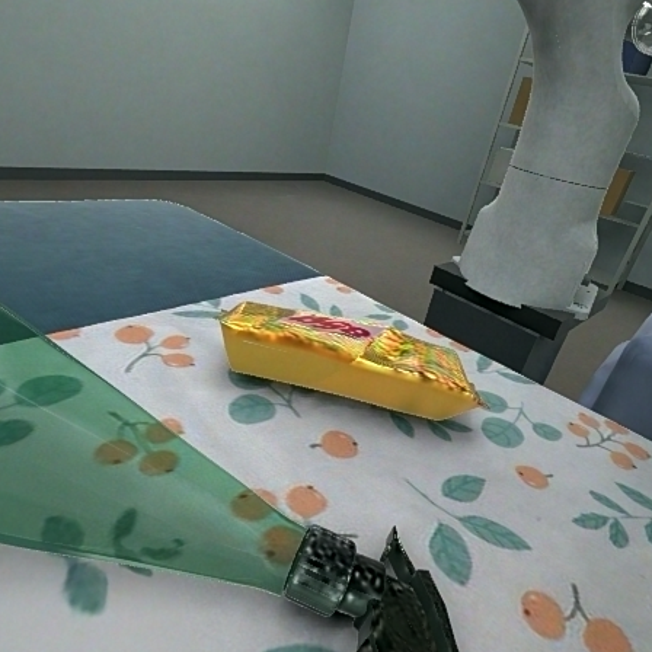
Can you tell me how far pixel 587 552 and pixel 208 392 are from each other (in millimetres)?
246

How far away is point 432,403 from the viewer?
306 millimetres

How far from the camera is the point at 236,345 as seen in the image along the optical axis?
313 mm

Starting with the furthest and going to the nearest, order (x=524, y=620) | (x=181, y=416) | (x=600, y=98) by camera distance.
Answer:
(x=600, y=98) → (x=181, y=416) → (x=524, y=620)

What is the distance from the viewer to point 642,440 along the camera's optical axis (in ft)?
1.19

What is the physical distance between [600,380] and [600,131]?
0.31 meters

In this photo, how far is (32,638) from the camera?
0.17 m

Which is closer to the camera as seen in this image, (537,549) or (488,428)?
(537,549)

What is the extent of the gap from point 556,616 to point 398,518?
85 millimetres

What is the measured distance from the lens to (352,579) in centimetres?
18.4

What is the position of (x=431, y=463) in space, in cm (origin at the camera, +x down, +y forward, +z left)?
(8.8, 29.2, -6.7)

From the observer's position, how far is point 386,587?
0.19m

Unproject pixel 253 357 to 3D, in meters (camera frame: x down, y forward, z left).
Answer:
(0.021, 0.316, 0.048)

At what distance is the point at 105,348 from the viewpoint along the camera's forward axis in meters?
0.34

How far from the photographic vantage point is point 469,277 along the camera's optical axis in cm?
57.2

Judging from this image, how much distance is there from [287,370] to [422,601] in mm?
168

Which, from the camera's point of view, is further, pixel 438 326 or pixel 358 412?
pixel 438 326

